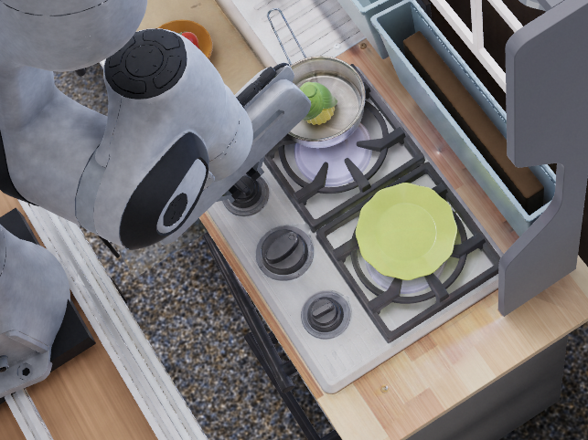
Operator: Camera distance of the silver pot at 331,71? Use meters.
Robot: From the lens, the silver pot at 331,71 is about 1.37 meters away.
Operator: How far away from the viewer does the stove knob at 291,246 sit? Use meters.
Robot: The stove knob at 291,246 is at a depth of 1.31 meters.
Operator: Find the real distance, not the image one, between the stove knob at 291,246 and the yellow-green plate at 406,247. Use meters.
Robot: In the real scene, the stove knob at 291,246 and the yellow-green plate at 406,247 are separated by 0.11 meters, point to point.
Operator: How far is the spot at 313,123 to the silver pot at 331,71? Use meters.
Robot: The distance of the spot at 313,123 from the silver pot at 331,71 is about 0.06 meters.
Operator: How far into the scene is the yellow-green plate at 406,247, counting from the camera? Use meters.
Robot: The camera sees the yellow-green plate at 406,247 at a depth of 1.29 meters.
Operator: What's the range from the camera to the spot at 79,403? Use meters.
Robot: The range from the camera to the spot at 79,403 is 1.32 meters.
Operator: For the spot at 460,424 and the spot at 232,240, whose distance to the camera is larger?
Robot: For the spot at 460,424 versus the spot at 232,240, the deeper object is the spot at 460,424.
